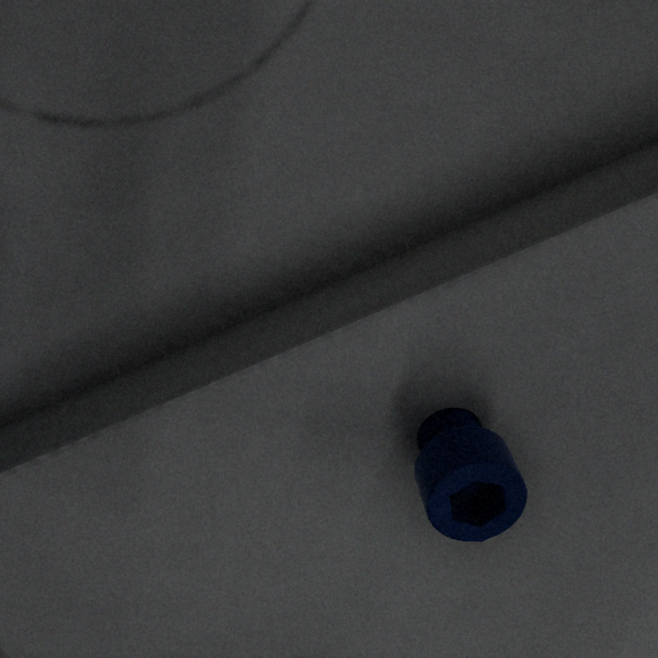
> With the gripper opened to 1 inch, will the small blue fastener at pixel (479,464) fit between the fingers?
yes
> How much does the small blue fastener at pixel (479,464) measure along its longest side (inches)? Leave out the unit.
0.7
